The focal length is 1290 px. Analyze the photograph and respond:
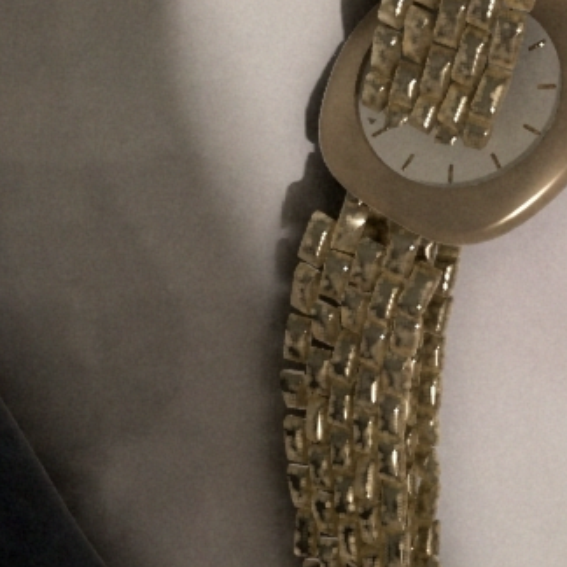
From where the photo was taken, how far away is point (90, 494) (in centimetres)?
16.4

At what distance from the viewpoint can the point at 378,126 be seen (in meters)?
0.149

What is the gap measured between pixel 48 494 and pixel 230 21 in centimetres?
5.7

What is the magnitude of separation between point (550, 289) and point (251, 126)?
0.050 meters

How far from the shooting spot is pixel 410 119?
0.147 meters

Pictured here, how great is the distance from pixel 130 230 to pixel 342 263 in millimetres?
26

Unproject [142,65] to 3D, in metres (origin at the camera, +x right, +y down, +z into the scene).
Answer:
(-0.016, -0.025, 0.149)

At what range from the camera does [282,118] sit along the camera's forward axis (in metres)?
0.156

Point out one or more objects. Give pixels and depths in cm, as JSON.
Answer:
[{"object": "small gold watch", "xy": [440, 133], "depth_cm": 14.6}]

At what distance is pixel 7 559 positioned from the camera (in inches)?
5.39

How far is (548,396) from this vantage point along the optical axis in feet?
0.596

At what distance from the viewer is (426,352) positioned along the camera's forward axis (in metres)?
0.157

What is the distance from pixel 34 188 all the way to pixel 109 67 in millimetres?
16

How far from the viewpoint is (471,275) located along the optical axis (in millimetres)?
171

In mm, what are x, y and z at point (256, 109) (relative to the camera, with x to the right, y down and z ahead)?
(-3, -21, 155)
